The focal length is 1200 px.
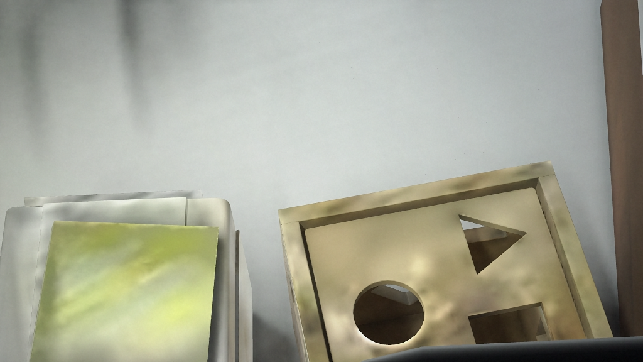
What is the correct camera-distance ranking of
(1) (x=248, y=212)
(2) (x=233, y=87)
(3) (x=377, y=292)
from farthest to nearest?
(2) (x=233, y=87), (1) (x=248, y=212), (3) (x=377, y=292)

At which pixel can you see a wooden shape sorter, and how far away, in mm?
(342,274), 585 mm

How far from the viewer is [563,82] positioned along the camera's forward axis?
2.655 feet

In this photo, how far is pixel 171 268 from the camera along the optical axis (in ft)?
1.870

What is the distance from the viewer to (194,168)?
0.780 metres

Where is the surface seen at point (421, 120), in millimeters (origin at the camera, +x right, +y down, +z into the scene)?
(66, -40, 796)

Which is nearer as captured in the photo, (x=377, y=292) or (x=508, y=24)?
(x=377, y=292)

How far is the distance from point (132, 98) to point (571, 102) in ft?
0.963

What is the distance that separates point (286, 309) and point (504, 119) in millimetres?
197

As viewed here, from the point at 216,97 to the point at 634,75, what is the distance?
275mm

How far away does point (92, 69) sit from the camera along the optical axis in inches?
32.43

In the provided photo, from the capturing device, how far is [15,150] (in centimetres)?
79.0

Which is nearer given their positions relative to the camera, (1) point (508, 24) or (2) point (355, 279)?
(2) point (355, 279)

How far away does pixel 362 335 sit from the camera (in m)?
0.568

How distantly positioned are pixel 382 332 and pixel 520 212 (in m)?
0.148

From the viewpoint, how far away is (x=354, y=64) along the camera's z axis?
821 mm

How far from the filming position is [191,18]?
2.772 ft

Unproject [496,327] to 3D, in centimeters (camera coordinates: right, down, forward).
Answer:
(10.3, 8.6, 71.0)
